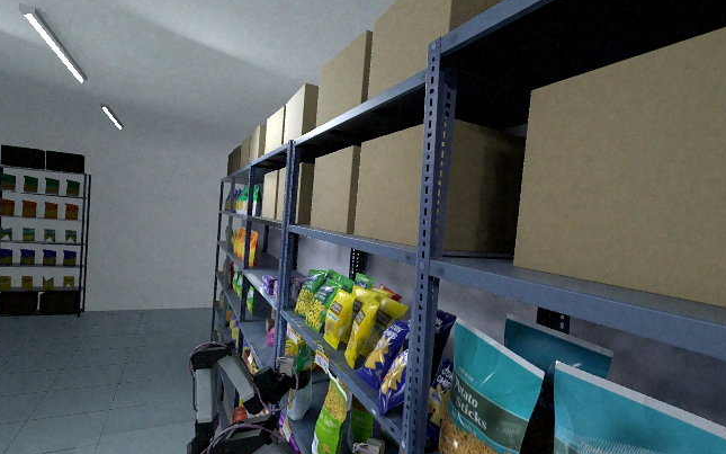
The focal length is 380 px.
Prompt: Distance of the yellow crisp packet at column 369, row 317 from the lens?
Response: Around 112.3 centimetres

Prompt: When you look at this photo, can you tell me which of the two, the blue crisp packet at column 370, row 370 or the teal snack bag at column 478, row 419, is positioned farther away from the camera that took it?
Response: The blue crisp packet

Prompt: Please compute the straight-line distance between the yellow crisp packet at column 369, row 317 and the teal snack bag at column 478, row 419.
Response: Around 56.6 centimetres

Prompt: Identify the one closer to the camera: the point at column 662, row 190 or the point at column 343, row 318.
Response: The point at column 662, row 190

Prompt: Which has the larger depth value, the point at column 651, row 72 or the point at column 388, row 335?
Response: The point at column 388, row 335

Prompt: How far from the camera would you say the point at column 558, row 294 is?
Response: Around 43.0 centimetres

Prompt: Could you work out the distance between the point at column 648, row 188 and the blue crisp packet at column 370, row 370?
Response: Around 76.4 centimetres

